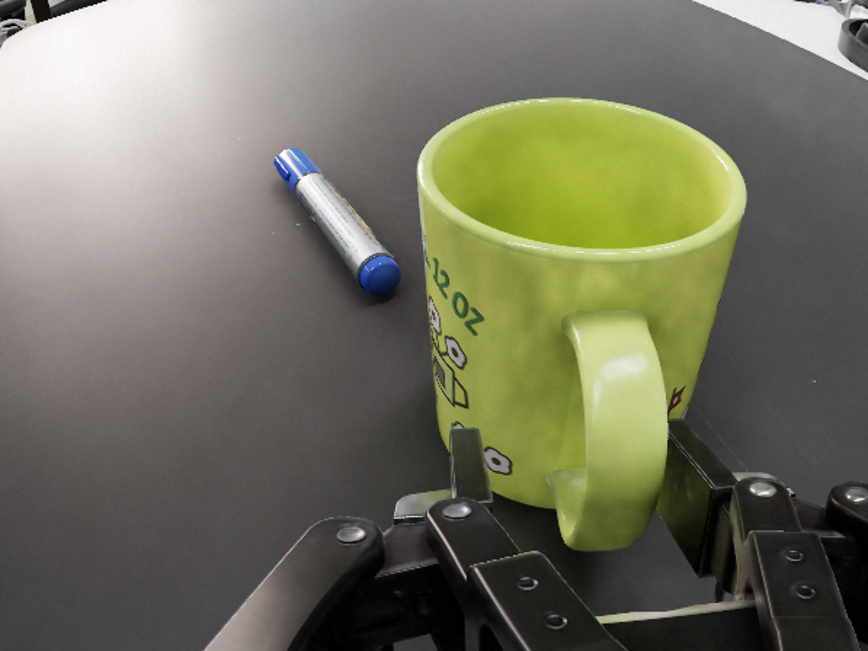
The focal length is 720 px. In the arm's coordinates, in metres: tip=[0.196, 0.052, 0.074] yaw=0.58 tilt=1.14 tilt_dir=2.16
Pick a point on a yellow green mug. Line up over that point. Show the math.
Yellow green mug: pixel (582, 215)
Spot straight below the gripper: (550, 558)
Error right in the image ~ 0.021 m
Error up in the image ~ 0.094 m
Image right, in the arm's axes = (cos(yaw), sin(yaw)) = (cos(0.58), sin(0.58)) = (0.836, 0.548)
Image up, in the arm's axes = (-sin(yaw), cos(yaw)) = (-0.548, 0.836)
Move = error right * image right + error up * image up = 0.021 * (0.836, 0.548) + 0.094 * (-0.548, 0.836) = (-0.034, 0.090) m
Target = tip + move = (0.196, 0.052) + (-0.034, 0.090) = (0.162, 0.142) m
Length of the move = sqrt((-0.034)**2 + 0.090**2) = 0.096 m
Lined up before moving (within 0.02 m)? 0.096 >= 0.02, so no
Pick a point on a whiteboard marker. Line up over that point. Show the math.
Whiteboard marker: pixel (317, 192)
Spot straight below the gripper: (550, 558)
Error right in the image ~ -0.081 m
Error up in the image ~ 0.188 m
Image right, in the arm's axes = (cos(yaw), sin(yaw)) = (cos(0.58), sin(0.58)) = (0.836, 0.548)
Image up, in the arm's axes = (-sin(yaw), cos(yaw)) = (-0.548, 0.836)
Move = error right * image right + error up * image up = -0.081 * (0.836, 0.548) + 0.188 * (-0.548, 0.836) = (-0.171, 0.113) m
Target = tip + move = (0.196, 0.052) + (-0.171, 0.113) = (0.025, 0.165) m
Length of the move = sqrt((-0.171)**2 + 0.113**2) = 0.205 m
Lined up before moving (within 0.02 m)? 0.205 >= 0.02, so no
